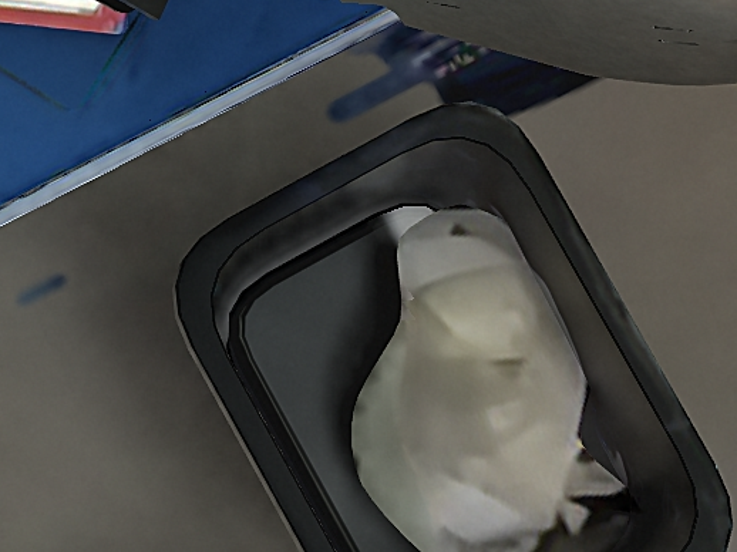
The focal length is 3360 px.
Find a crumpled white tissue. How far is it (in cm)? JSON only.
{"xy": [507, 410], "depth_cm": 185.7}
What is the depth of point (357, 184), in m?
1.818
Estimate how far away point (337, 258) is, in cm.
193.8
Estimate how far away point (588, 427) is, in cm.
192.8
